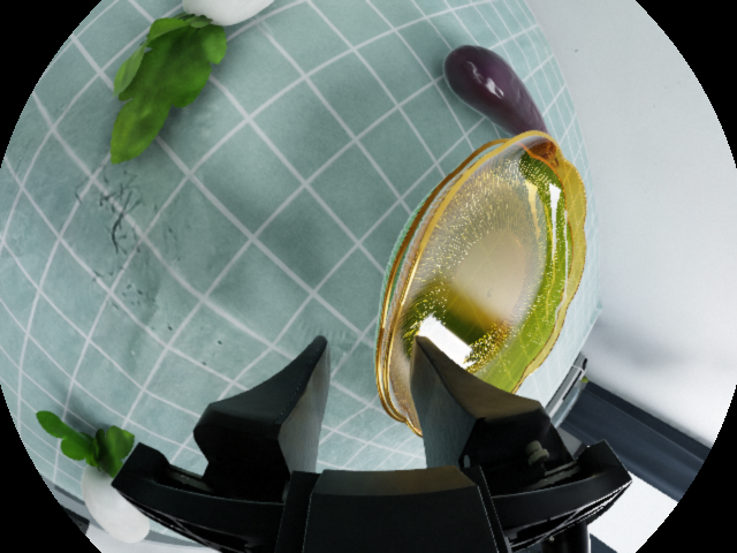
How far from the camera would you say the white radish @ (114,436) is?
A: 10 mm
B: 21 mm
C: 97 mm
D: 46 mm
C

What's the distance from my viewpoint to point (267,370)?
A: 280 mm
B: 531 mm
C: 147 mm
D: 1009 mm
C

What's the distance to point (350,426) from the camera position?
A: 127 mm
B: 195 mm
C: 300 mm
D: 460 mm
B

